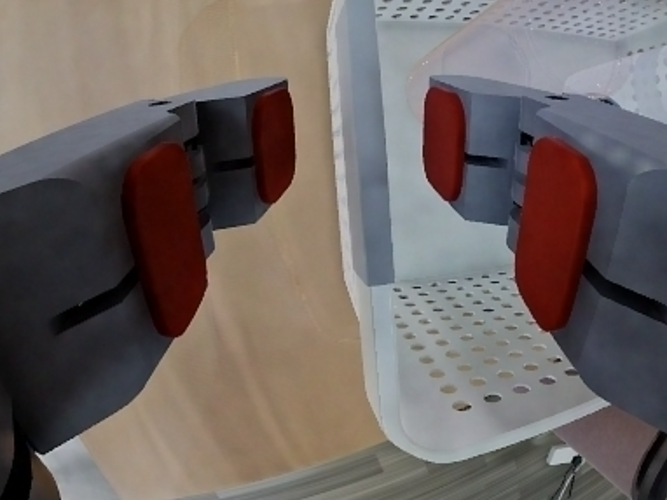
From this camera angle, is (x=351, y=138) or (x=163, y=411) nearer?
(x=351, y=138)

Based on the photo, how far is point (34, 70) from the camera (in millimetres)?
286

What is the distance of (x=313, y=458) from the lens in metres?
0.382

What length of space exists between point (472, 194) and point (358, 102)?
1.81 inches

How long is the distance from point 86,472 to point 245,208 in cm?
153.9

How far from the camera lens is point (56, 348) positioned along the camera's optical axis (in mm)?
48

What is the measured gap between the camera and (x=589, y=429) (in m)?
0.405

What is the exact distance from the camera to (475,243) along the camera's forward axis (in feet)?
1.169

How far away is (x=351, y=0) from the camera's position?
0.383 ft

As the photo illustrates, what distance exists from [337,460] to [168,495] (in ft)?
3.168

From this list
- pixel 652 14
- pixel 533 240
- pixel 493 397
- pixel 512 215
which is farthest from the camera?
pixel 493 397

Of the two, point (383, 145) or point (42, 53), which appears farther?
point (42, 53)

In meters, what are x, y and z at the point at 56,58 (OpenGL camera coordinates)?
(-0.246, 0.153, -0.287)

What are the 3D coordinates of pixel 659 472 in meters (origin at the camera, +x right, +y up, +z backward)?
(0.303, -0.234, -0.287)

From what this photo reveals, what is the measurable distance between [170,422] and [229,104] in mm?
353

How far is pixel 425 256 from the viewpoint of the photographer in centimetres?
35.2

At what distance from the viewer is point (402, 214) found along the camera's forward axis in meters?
0.343
